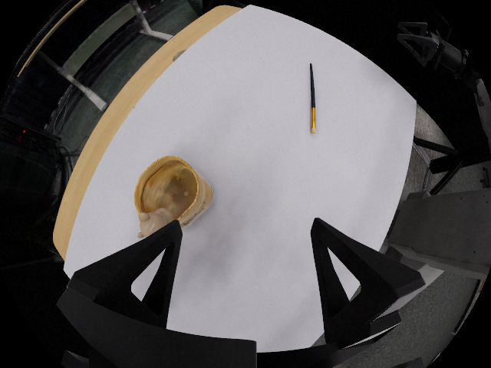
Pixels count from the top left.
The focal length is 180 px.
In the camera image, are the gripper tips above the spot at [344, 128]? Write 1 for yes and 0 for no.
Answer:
0
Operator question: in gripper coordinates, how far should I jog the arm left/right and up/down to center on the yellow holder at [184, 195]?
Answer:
left 3.4 in; down 2.0 in
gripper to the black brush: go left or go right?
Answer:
right
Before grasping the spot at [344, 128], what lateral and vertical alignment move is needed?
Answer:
right 6.3 in; up 1.3 in
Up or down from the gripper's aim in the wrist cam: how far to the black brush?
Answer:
up 3.1 in
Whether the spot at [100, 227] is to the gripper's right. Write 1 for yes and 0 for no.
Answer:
0
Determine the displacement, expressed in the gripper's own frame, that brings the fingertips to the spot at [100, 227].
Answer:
left 10.1 in; down 4.0 in; forward 3.0 in
